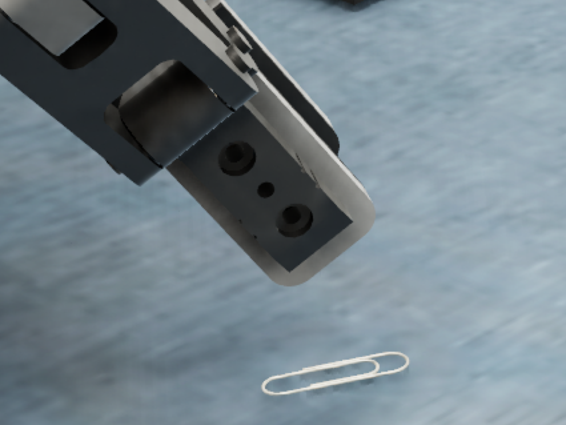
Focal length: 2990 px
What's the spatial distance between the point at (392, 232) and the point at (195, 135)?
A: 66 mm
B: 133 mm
B
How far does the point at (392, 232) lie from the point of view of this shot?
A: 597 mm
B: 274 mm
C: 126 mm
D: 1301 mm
A
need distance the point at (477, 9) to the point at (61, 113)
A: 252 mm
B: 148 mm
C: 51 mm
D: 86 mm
A
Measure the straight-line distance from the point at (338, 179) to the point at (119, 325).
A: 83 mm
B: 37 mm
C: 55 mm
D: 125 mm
A
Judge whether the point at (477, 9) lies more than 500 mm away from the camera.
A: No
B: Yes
B
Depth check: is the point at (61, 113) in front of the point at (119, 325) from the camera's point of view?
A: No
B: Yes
B
